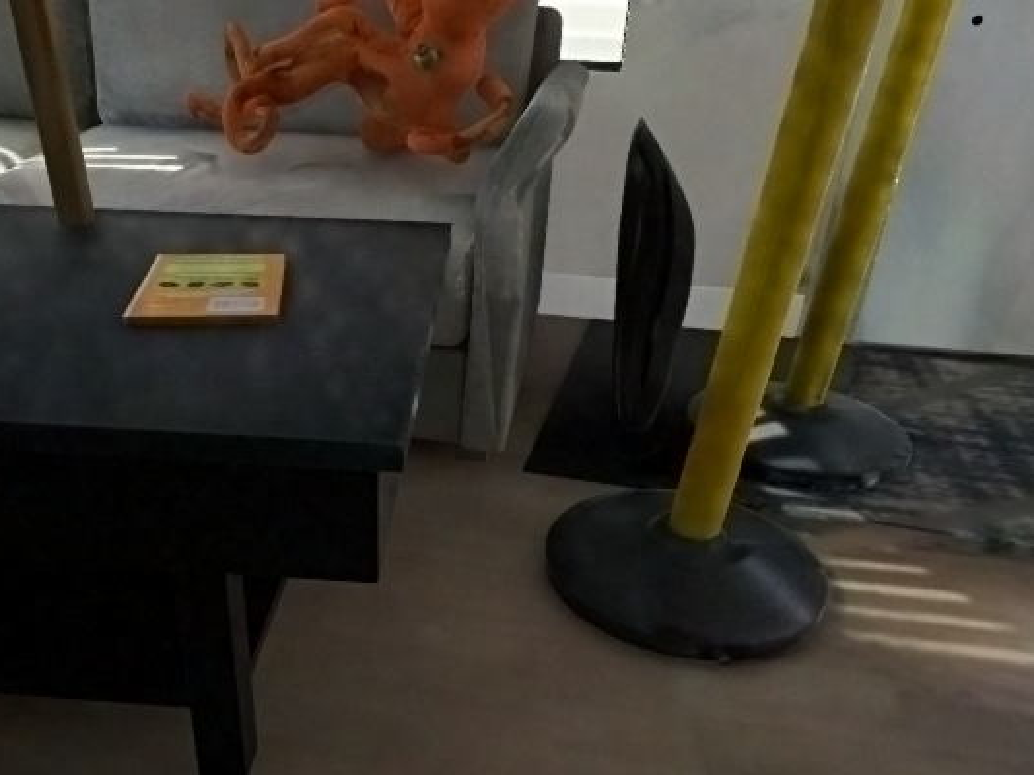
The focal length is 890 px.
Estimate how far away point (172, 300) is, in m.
0.80
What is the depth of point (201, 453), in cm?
59.8
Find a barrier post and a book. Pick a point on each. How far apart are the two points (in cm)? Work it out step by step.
Barrier post: pixel (809, 430), depth ≈ 140.4 cm
Book: pixel (208, 302), depth ≈ 80.1 cm
Difference in the image plane ≈ 81.1 cm
Depth difference = 140.4 − 80.1 = 60.3 cm
Total distance = √(difference in the image plane² + depth difference²) = √(81.1² + 60.3²) = 101.1 cm
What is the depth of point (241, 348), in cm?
72.6
